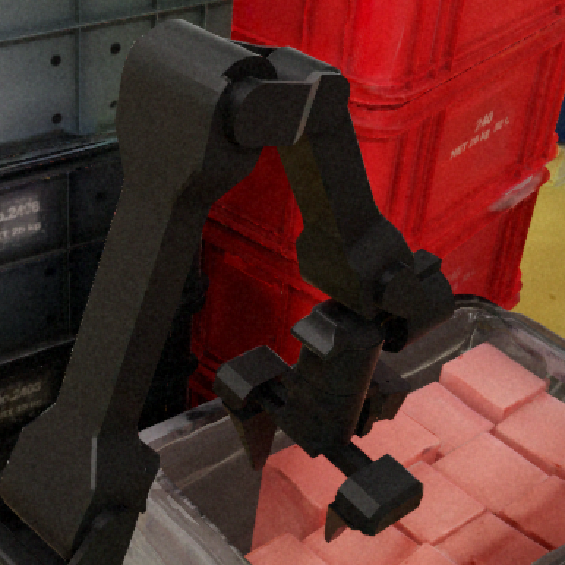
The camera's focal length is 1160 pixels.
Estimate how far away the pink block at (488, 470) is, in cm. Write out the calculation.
Physical span ≈ 8.5 cm
Endpoints: (459, 447), (521, 496)
Apparent span = √((521 − 459)² + (496 − 447)²) = 79 px
Depth = focal length × physical span / apparent span = 1160 × 8.5 / 79 = 124.8 cm
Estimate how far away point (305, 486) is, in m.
1.149
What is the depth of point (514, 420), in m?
1.264
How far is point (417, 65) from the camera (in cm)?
124.6
